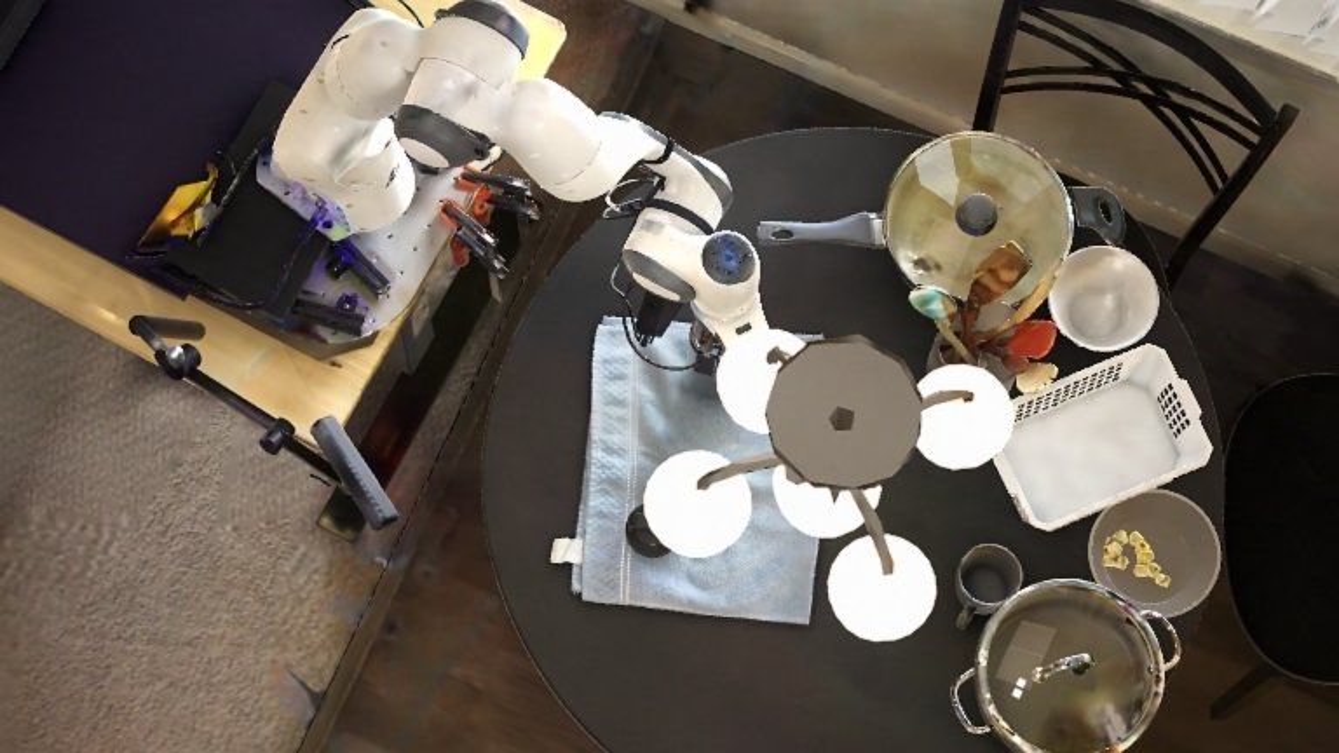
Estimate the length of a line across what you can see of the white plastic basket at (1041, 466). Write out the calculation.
True span ~ 29.9 cm
Edges: (1000, 478), (1193, 397)
Apparent span = sqrt((1193 - 1000)**2 + (478 - 397)**2) = 209 px
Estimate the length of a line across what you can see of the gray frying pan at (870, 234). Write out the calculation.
True span ~ 18.6 cm
Edges: (756, 230), (881, 230)
Apparent span = 881 - 756 = 125 px
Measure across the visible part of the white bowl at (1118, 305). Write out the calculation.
True span ~ 15.1 cm
Edges: (1084, 348), (1125, 251)
Apparent span = sqrt((1125 - 1084)**2 + (348 - 251)**2) = 105 px
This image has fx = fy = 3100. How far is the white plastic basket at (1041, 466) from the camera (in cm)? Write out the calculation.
Depth = focal length * true span / apparent span = 3100 * 29.9 / 209 = 443.5 cm
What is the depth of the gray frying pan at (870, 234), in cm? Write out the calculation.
Depth = focal length * true span / apparent span = 3100 * 18.6 / 125 = 461.3 cm
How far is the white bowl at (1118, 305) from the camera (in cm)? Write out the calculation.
Depth = focal length * true span / apparent span = 3100 * 15.1 / 105 = 445.8 cm
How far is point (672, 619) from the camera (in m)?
4.37
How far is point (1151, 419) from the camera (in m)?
4.45
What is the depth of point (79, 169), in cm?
441.2
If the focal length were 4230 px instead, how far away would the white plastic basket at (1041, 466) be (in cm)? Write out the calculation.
Depth = focal length * true span / apparent span = 4230 * 29.9 / 209 = 605.2 cm
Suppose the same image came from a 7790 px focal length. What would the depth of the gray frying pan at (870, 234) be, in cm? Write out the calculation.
Depth = focal length * true span / apparent span = 7790 * 18.6 / 125 = 1159.2 cm
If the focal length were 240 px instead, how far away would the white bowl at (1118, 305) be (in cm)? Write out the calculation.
Depth = focal length * true span / apparent span = 240 * 15.1 / 105 = 34.5 cm
